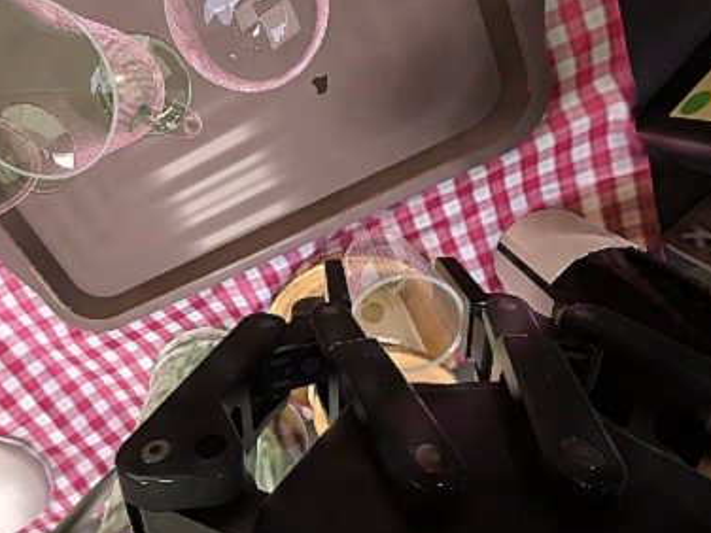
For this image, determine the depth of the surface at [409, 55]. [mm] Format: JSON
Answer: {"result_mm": 297}
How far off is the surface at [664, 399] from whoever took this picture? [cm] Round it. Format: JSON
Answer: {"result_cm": 11}
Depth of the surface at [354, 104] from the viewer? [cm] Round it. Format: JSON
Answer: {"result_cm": 31}
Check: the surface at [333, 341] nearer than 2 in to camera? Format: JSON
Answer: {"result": false}
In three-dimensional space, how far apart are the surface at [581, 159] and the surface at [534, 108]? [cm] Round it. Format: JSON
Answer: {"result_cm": 6}
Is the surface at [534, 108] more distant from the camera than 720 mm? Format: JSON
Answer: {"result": false}
